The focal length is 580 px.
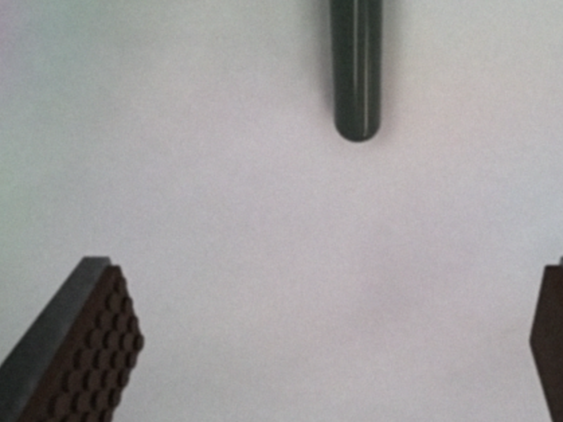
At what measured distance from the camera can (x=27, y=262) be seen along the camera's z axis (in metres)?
0.302

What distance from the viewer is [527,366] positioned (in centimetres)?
33.2

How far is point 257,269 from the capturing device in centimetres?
28.9

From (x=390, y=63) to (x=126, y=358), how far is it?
0.436ft

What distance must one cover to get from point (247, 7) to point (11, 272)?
0.194 m

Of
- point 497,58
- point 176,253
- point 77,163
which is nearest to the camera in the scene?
point 497,58

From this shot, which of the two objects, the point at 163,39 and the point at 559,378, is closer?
the point at 559,378

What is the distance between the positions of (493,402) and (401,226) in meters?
0.182

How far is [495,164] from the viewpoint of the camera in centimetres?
22.4

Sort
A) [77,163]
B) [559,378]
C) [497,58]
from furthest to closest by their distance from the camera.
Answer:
[77,163] → [497,58] → [559,378]

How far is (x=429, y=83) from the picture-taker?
0.201 meters

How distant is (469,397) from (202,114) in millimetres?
257

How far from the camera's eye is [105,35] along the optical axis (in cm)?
20.4

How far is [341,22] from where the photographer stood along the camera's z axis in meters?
0.169

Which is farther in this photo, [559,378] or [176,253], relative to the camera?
[176,253]

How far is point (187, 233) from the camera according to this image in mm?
275

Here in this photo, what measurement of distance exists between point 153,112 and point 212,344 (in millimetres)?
163

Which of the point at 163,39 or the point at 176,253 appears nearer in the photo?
the point at 163,39

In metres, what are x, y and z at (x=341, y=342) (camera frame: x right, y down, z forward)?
(0.035, 0.073, 0.330)

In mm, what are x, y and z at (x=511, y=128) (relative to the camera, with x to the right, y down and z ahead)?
(88, -32, 210)

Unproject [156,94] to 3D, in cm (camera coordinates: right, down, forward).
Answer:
(-4.5, -4.3, 22.0)

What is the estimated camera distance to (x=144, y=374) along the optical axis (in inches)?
14.74

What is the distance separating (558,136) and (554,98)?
0.018 meters
